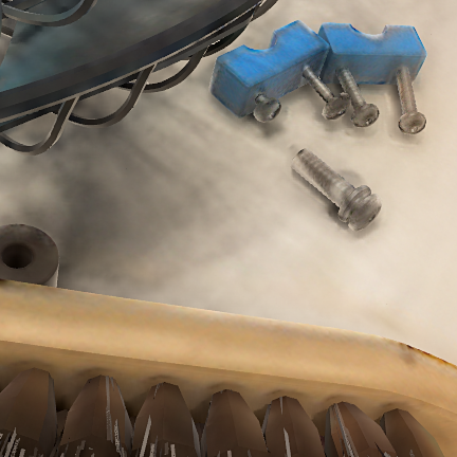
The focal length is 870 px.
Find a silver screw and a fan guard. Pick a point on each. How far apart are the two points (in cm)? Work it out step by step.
Silver screw: pixel (311, 169), depth ≈ 19.0 cm
Fan guard: pixel (167, 42), depth ≈ 12.8 cm
Offset in the image plane ≈ 2.6 cm
Depth offset = 19.0 − 12.8 = 6.2 cm
Straight-line distance = √(offset in the image plane² + depth offset²) = √(2.6² + 6.2²) = 6.7 cm
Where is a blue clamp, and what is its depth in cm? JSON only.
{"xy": [253, 78], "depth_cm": 19.4}
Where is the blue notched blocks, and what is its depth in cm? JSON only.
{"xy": [383, 66], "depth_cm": 21.6}
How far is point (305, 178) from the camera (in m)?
0.192
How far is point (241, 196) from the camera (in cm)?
18.7
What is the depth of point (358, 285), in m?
0.182
